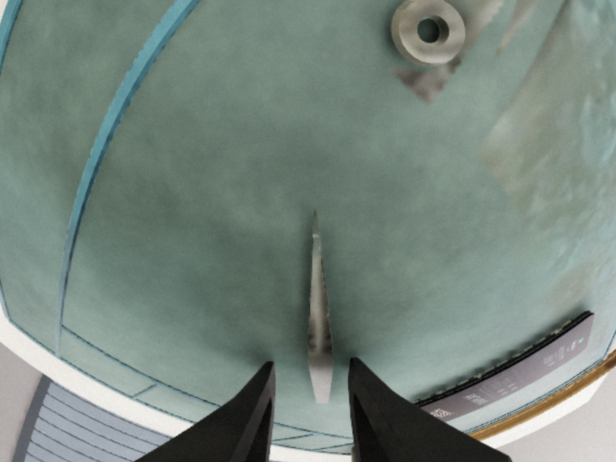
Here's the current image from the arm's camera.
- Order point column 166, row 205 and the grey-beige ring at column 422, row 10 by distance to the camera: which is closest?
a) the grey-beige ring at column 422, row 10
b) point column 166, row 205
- a) the grey-beige ring at column 422, row 10
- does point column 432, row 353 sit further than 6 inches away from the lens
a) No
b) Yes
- a) No
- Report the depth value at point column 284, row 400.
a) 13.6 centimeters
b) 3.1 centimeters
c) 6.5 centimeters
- a) 13.6 centimeters
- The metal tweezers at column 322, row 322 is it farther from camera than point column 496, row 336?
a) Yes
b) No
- b) No
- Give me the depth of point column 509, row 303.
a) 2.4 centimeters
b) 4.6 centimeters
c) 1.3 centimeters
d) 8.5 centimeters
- d) 8.5 centimeters
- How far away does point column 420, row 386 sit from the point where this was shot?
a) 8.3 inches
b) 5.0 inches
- b) 5.0 inches
